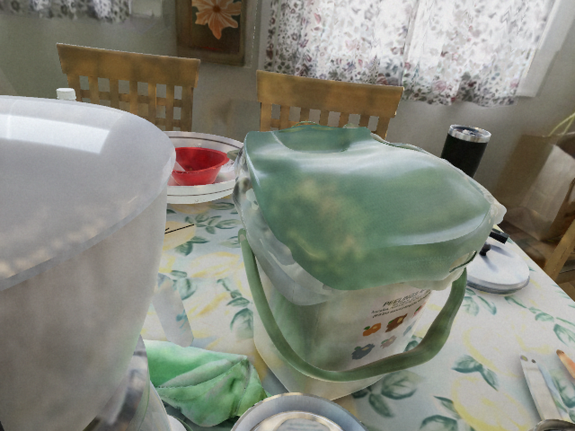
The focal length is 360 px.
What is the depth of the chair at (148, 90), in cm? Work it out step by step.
Actual span ≈ 38.1 cm
Edge pixels: (68, 81), (192, 96)
Span in pixels = √((192 − 68)² + (96 − 81)²) = 125 px
Depth = focal length × actual span / span in pixels = 360 × 38.1 / 125 = 109.7 cm
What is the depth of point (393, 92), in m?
1.025
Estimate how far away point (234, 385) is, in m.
0.371
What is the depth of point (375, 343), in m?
0.343
